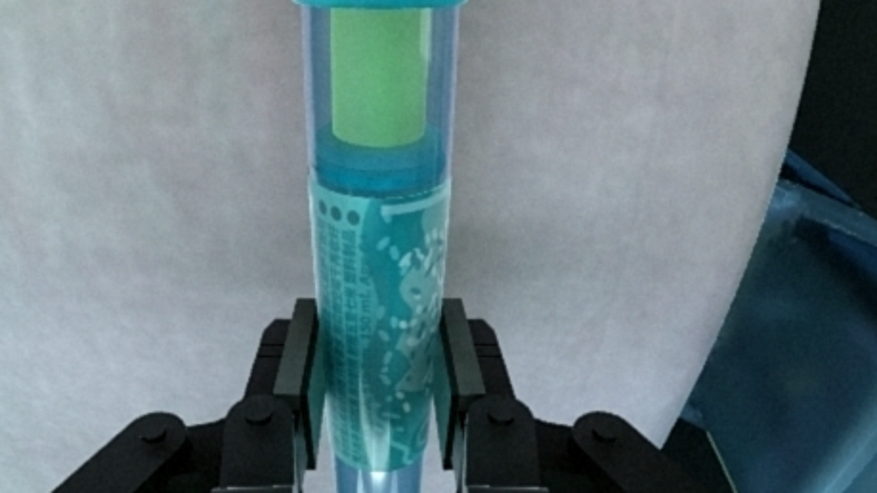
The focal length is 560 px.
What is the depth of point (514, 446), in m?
0.09
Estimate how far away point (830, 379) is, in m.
0.25
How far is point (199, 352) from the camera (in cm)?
19.1
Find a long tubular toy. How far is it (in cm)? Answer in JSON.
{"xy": [375, 88], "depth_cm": 8.5}
